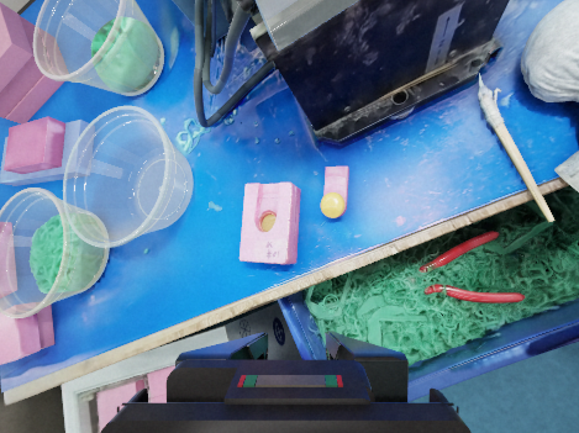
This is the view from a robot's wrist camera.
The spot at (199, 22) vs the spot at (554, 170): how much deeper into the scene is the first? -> 0.045 metres.
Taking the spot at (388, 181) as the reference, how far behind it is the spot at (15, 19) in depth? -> 0.170 metres.
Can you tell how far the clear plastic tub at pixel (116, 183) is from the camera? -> 0.311 metres.
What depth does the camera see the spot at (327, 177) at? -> 0.226 metres.
